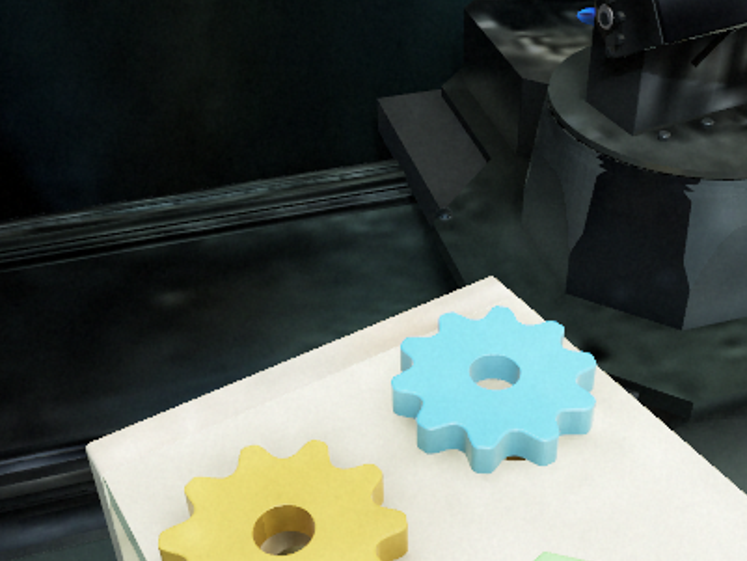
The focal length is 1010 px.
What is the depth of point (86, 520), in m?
0.393
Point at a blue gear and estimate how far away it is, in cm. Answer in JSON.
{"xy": [455, 369], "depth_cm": 26.0}
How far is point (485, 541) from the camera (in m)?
0.228
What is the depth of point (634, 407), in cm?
26.3
